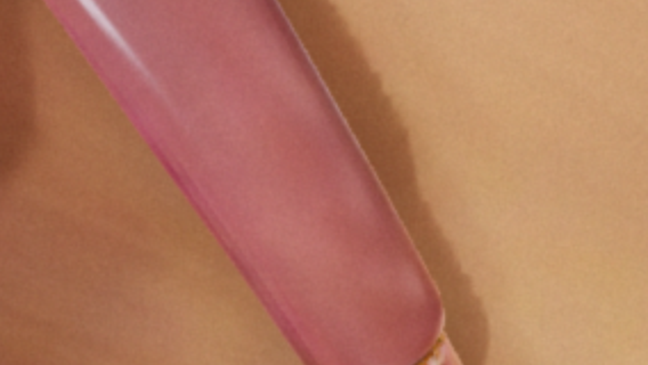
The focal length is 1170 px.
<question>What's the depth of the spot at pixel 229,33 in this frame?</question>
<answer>13.0 cm</answer>
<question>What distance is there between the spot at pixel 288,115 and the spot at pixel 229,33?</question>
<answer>1.1 cm</answer>
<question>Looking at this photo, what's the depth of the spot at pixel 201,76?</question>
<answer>13.0 cm</answer>
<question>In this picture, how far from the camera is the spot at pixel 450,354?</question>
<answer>14.5 cm</answer>
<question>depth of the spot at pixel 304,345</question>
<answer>13.9 cm</answer>
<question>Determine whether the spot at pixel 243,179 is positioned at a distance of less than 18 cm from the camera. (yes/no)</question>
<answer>yes</answer>
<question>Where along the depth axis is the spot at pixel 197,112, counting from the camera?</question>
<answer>13.0 cm</answer>
